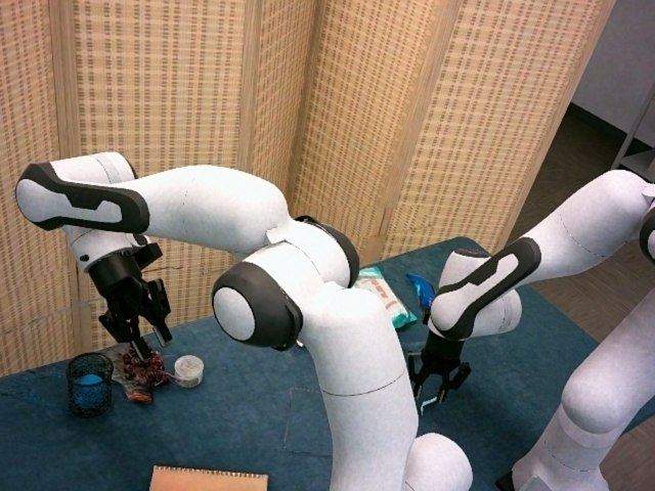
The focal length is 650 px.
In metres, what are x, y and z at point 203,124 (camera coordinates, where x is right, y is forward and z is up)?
(-0.356, 1.861, 0.348)

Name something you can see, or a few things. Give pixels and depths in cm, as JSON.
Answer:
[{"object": "black mesh pen cup", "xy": [80, 410], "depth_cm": 127.5}]

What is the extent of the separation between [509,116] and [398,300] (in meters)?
0.834

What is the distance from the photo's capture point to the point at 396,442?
772 mm

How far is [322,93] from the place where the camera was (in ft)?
7.644

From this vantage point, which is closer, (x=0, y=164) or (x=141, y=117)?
(x=0, y=164)

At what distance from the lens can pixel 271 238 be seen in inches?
31.69

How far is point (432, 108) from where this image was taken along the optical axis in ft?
6.790

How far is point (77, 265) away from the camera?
2.020m

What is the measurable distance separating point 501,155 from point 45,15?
57.11 inches

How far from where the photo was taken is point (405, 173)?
7.211 ft

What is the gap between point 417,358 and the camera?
1.348m

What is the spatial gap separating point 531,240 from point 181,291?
1.463 meters

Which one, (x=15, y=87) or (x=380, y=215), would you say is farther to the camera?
(x=380, y=215)

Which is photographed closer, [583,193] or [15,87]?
[583,193]

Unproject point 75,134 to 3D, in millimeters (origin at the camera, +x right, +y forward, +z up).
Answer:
(-682, 1756, 300)

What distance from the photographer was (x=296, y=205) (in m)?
2.642

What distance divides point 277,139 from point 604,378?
4.864 feet
